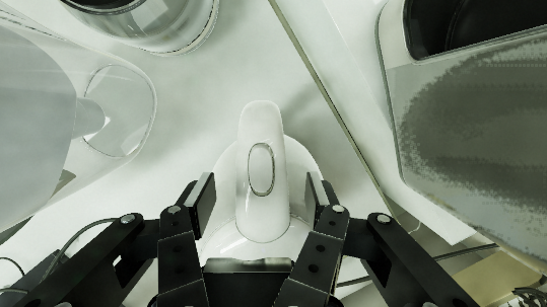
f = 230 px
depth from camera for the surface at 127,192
about 39.4 centimeters
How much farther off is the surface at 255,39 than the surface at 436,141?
about 16.9 centimeters
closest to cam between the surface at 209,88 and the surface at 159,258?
the surface at 159,258
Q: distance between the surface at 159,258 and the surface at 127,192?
about 38.8 centimeters
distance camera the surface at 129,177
about 38.9 centimeters
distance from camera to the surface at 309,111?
about 36.9 centimeters
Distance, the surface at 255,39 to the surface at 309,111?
about 13.5 centimeters
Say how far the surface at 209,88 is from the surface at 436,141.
about 30.3 centimeters
